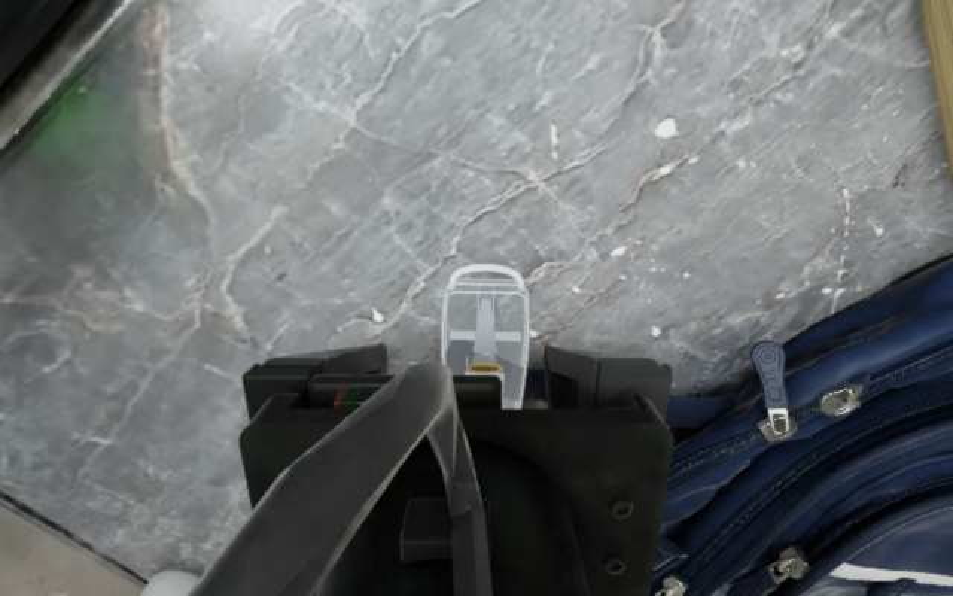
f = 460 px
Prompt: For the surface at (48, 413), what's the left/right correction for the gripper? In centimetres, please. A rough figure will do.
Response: 25 centimetres to the left

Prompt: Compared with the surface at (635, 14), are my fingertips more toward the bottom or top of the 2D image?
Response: Bottom

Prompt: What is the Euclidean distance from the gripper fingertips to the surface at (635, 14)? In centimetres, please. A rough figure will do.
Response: Roughly 15 centimetres

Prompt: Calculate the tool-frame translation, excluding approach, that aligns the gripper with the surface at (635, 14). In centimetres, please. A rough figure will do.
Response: 6 centimetres to the right, then 14 centimetres up

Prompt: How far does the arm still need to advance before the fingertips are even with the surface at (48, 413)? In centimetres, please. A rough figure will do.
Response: Roughly 5 centimetres

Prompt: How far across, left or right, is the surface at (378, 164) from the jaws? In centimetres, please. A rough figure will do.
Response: 4 centimetres to the left

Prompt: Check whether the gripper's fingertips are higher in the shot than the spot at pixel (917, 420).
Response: Yes

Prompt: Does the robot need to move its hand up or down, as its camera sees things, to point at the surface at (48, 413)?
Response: Down

